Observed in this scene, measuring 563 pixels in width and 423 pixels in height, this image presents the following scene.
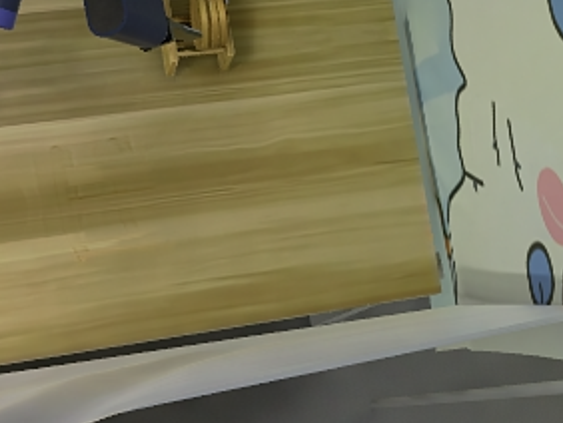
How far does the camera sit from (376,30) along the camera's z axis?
165.1 centimetres

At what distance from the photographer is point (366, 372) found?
2.33 metres

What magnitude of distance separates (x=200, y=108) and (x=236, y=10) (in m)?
0.14

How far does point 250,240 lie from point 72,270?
21.8 centimetres

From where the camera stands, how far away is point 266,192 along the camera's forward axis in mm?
1589

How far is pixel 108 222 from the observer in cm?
154.8

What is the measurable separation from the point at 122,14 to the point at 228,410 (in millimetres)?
1139

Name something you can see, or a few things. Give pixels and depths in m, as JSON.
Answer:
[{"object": "light wooden coaster holder", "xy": [168, 58], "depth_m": 1.545}]

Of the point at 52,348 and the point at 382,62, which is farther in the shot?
the point at 382,62

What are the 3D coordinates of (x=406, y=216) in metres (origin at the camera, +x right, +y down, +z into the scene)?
(0.160, 0.006, 1.615)

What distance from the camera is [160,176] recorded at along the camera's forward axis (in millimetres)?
1569

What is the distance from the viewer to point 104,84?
1.58m

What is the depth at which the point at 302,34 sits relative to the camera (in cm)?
163.2

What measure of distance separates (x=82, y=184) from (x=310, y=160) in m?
0.28

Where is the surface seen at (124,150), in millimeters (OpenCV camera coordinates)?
(-192, -75, 1567)

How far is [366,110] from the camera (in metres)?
1.63
